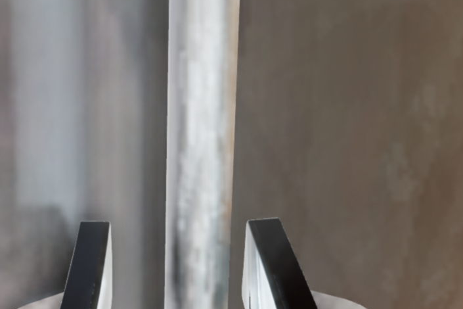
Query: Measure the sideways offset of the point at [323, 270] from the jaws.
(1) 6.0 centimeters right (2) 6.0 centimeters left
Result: (1)
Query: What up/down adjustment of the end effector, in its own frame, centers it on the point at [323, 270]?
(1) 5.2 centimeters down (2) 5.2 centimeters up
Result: (1)
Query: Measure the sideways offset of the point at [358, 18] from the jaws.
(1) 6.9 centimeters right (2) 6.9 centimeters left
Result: (1)
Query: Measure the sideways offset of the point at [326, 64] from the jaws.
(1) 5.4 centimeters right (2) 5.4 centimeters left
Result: (1)
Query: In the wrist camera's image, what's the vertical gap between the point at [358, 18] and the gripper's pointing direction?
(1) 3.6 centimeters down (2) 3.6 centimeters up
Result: (2)
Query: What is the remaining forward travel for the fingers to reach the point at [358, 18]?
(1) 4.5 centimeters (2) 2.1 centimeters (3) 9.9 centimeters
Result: (3)
